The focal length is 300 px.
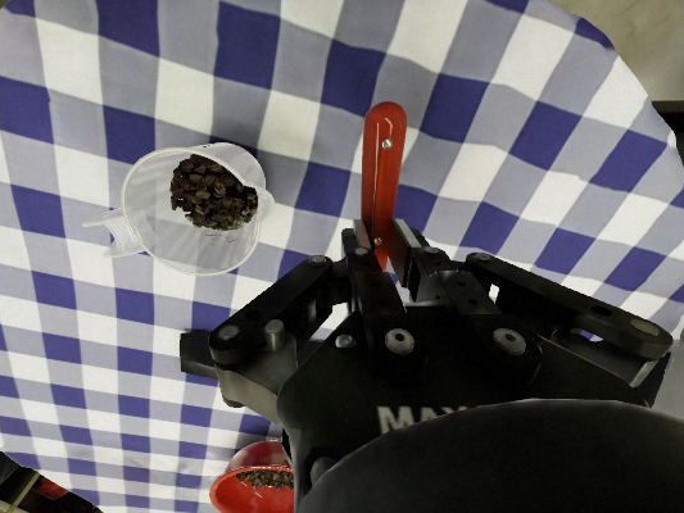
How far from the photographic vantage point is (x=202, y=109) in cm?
22.7

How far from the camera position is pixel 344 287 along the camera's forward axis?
123 mm

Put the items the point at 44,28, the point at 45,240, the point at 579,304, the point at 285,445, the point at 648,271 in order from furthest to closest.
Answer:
the point at 648,271, the point at 45,240, the point at 44,28, the point at 579,304, the point at 285,445

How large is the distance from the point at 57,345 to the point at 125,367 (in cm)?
7.7

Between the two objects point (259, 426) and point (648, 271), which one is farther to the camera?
point (259, 426)

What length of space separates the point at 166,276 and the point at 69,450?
1.235ft

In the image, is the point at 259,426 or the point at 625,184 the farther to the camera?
the point at 259,426

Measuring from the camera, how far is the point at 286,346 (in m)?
0.09

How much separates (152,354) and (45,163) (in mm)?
224

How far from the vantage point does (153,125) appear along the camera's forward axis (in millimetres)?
228

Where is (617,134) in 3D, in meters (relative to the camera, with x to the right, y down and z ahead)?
(0.220, -0.099, 0.265)

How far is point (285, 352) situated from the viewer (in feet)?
0.28

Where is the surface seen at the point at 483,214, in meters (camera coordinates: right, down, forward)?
(0.127, -0.038, 0.289)

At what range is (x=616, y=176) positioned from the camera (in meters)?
0.28

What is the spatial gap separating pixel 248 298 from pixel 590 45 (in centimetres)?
34.7

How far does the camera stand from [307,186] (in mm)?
262

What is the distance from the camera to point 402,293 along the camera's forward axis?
0.32 meters
